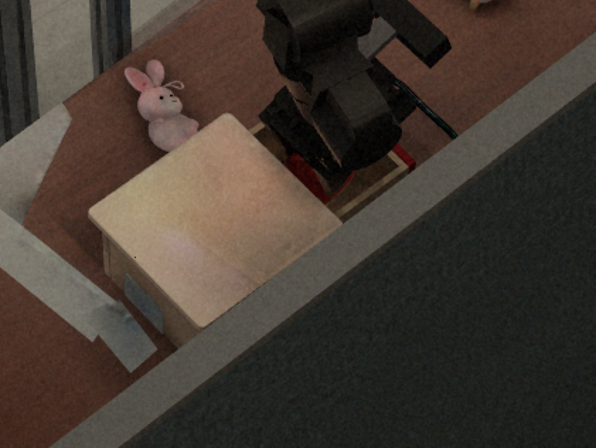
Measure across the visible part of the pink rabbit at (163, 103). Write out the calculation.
True size ~ 3.6 cm
Edges: (140, 113), (178, 98)
Apparent size = sqrt((178 - 140)**2 + (113 - 98)**2) = 41 px
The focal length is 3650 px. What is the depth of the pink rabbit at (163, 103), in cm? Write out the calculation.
Depth = focal length * true size / apparent size = 3650 * 3.6 / 41 = 320.5 cm
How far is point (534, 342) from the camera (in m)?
3.165
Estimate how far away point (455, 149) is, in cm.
283.1
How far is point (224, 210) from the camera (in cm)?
303.6
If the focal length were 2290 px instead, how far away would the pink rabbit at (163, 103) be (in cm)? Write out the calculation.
Depth = focal length * true size / apparent size = 2290 * 3.6 / 41 = 201.1 cm
